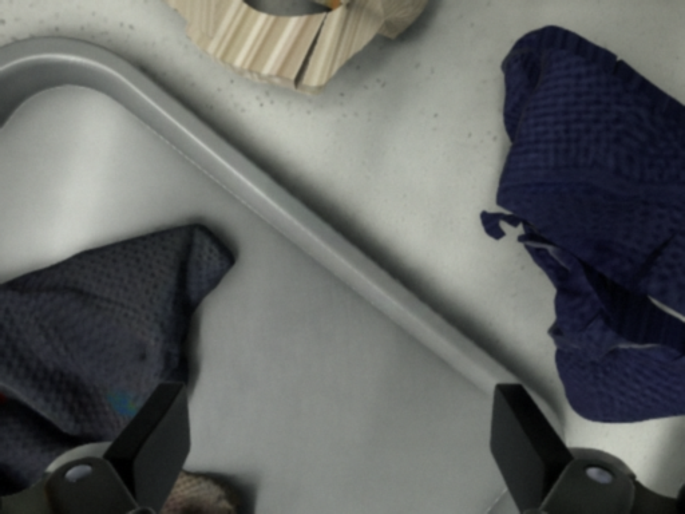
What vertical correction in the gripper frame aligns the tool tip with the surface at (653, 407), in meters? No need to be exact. down: 0.07 m
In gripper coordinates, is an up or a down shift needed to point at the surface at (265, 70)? up
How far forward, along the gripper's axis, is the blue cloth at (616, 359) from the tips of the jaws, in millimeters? 112 mm
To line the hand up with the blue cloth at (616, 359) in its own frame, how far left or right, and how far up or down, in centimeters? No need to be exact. right: 15 cm, then down: 4 cm
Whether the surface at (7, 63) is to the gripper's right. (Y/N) N
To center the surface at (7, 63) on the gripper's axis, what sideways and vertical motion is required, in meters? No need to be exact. left: 0.16 m, then up: 0.11 m
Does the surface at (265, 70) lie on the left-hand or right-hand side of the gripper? left
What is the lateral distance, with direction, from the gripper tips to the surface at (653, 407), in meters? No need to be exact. right: 0.17 m
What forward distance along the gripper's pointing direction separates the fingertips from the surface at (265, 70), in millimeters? 110 mm
